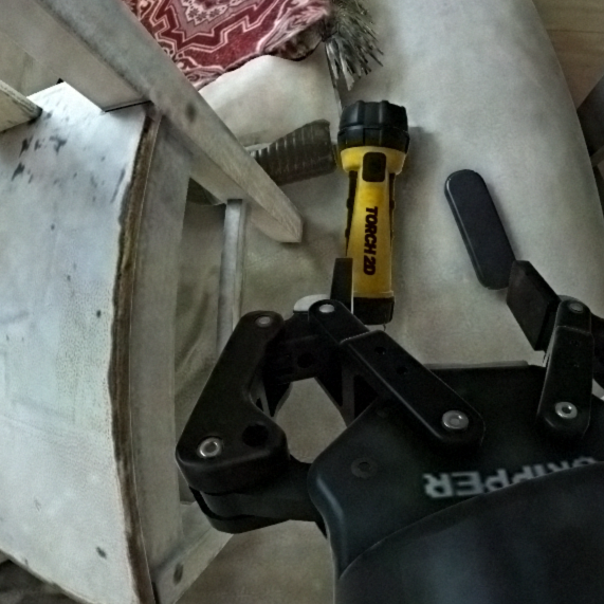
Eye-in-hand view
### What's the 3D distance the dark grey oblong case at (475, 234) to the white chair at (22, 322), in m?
~0.329 metres

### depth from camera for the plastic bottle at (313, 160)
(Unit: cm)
I'd estimate 38.2 centimetres.

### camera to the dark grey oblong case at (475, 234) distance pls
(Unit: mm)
About 312 millimetres from the camera.

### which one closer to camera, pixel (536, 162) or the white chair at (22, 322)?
The white chair at (22, 322), by the look of it.

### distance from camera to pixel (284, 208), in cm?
The camera is 37.5 centimetres from pixel (284, 208).

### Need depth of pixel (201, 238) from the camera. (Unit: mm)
I'd say 480 millimetres.

